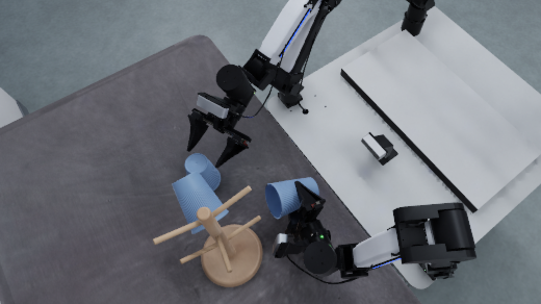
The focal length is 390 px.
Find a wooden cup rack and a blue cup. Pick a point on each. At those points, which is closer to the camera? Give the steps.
Wooden cup rack: at (240, 255), depth ≈ 94.3 cm
Blue cup: at (281, 198), depth ≈ 85.2 cm
Comparison: 85.2 < 94.3
Closer to the camera: blue cup
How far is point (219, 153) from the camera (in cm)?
108.4
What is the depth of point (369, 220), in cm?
101.3
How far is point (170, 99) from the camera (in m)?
1.16
